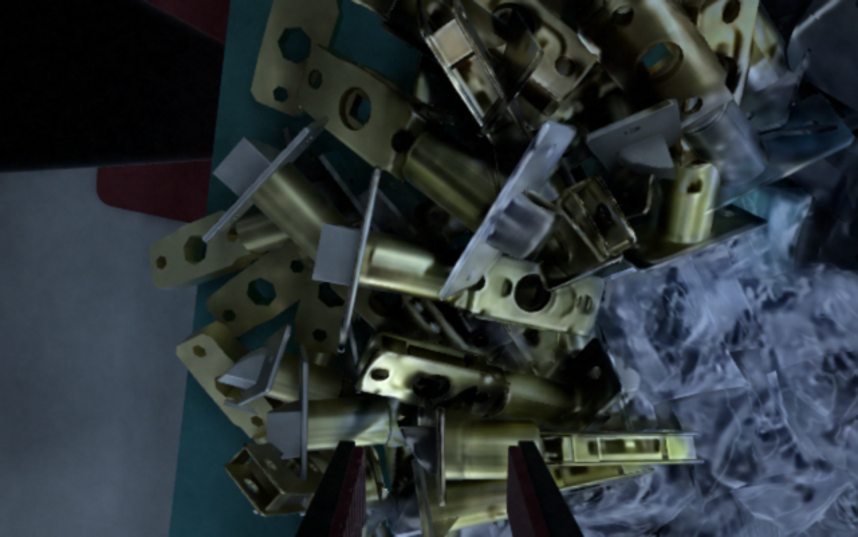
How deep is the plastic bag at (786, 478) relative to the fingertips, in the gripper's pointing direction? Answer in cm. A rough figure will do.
5 centimetres
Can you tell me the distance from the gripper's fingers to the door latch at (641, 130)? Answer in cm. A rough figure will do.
12 centimetres
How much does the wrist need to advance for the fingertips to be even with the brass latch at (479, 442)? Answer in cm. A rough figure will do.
2 centimetres
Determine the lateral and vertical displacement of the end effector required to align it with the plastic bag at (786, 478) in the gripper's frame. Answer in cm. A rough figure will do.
14 centimetres right, 3 centimetres down
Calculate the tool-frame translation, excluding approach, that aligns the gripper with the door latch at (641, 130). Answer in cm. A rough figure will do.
6 centimetres right, 10 centimetres up
